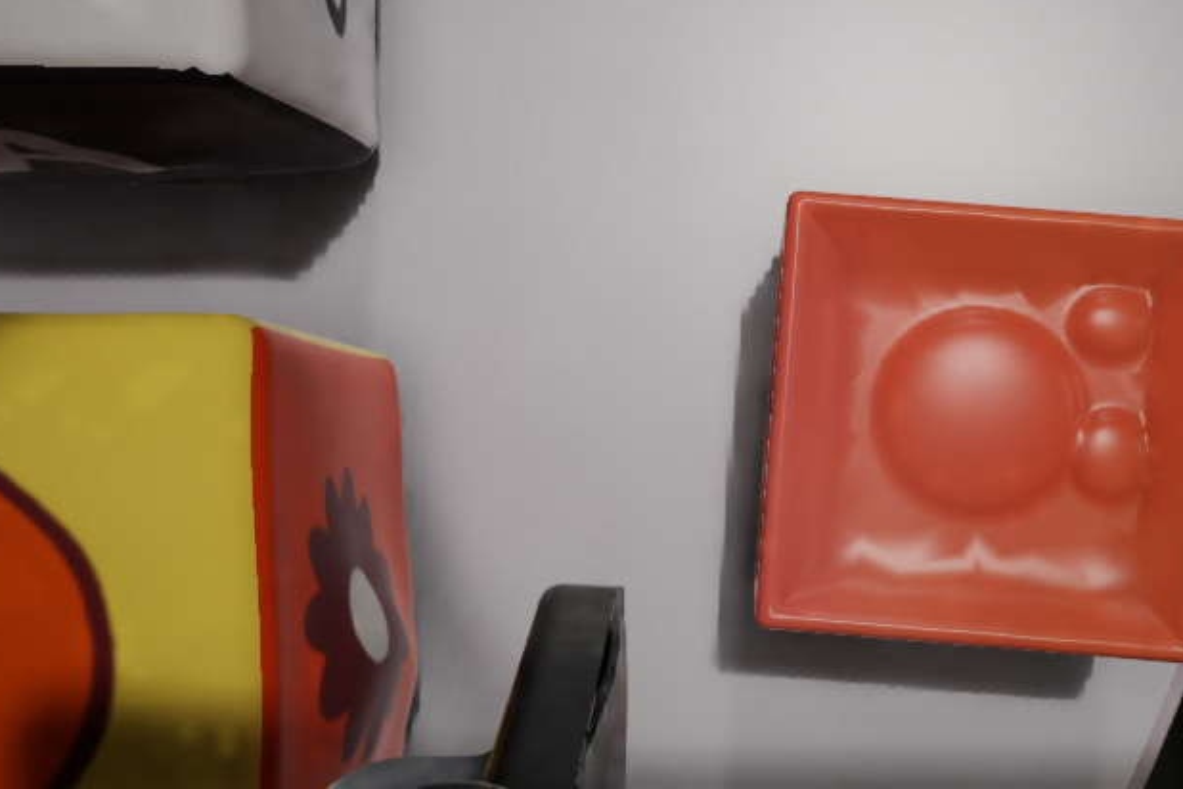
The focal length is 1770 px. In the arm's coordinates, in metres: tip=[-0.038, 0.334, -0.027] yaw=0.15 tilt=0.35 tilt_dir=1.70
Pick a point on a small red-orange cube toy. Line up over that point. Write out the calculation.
Small red-orange cube toy: at (1026, 420)
Spot straight below the gripper: (1016, 588)
Offset right in the picture ≈ 0.001 m
Offset up in the picture ≈ 0.020 m
Picture right, in the arm's axes = (cos(yaw), sin(yaw)) = (cos(0.15), sin(0.15)) = (0.989, 0.149)
Picture up, in the arm's axes = (-sin(yaw), cos(yaw)) = (-0.149, 0.989)
Move = offset right · picture right + offset up · picture up = 0.001 · (0.989, 0.149) + 0.020 · (-0.149, 0.989) = (-0.002, 0.020) m
New position = tip + move = (-0.038, 0.334) + (-0.002, 0.020) = (-0.040, 0.354) m
Length of the move = √((-0.002)² + 0.020²) = 0.02010 m
Lined up already (within 0.02 m)? 0.02010 ≥ 0.02, so no
